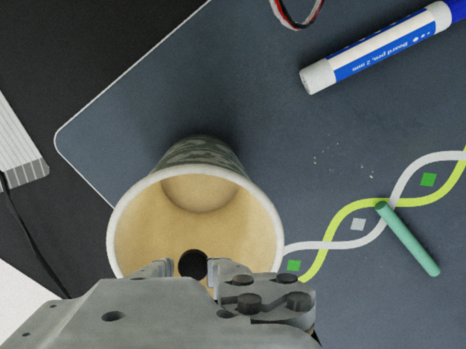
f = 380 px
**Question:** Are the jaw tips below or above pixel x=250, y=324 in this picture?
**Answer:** Above

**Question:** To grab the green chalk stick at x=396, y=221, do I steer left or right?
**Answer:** right

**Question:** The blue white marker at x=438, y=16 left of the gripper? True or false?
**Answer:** False

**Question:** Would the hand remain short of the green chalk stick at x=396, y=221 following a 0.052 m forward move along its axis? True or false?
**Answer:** True

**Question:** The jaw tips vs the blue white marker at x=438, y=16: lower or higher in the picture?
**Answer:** Lower

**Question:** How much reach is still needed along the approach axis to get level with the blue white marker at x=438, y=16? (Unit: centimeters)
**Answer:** 7.4

